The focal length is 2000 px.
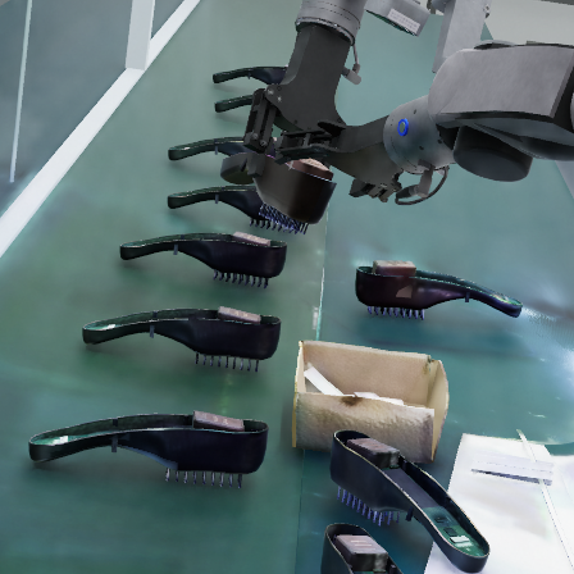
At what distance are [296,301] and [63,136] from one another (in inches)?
35.44

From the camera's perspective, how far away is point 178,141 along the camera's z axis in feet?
10.856

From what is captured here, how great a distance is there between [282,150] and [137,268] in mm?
816

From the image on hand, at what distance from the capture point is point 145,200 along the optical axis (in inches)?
111.61

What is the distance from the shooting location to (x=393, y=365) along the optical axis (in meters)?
2.020

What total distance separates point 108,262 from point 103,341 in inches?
15.51

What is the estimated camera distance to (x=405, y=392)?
6.640ft

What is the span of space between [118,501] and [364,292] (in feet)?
2.418

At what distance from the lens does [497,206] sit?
10.248ft

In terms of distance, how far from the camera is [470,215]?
9.927 ft

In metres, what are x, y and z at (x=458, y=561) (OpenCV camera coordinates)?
(0.137, 0.221, 1.596)

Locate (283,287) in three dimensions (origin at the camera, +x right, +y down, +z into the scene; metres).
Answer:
(-0.004, 0.001, 2.461)

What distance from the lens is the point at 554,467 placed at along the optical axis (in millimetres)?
1900

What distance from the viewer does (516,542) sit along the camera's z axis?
66.47 inches

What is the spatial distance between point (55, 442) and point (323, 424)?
26.3 cm

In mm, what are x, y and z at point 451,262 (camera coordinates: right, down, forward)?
(223, -34, 2704)

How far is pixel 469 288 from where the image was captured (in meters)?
2.364
